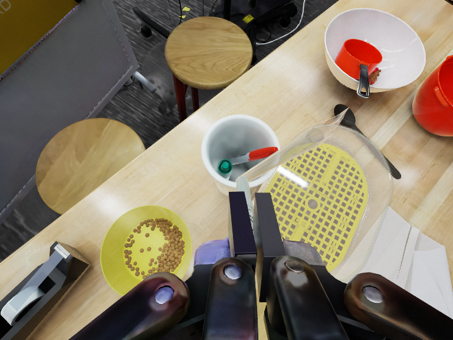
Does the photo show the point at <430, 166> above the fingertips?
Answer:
Yes.
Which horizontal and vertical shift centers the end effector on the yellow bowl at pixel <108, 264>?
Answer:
Move 168 mm left and 191 mm down to align with the yellow bowl at pixel <108, 264>.
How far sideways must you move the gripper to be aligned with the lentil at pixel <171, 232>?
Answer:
94 mm left or so.
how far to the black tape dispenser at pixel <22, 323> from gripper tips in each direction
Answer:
Roughly 250 mm left, 221 mm down and 76 mm forward.
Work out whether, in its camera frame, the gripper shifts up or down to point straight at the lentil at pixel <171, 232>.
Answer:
Head down to aim at the lentil at pixel <171, 232>.
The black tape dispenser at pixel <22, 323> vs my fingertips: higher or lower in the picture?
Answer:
The black tape dispenser at pixel <22, 323> is lower in the picture.
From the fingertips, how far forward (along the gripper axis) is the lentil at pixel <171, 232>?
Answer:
Approximately 188 mm.
